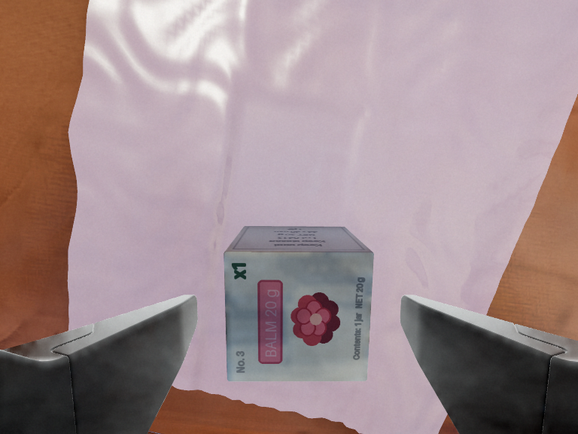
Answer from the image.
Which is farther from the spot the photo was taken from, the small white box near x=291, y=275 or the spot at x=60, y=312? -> the spot at x=60, y=312
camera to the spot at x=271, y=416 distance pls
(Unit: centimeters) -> 14.4 cm
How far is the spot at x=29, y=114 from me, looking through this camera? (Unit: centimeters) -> 12.1 cm
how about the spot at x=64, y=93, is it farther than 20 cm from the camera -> no
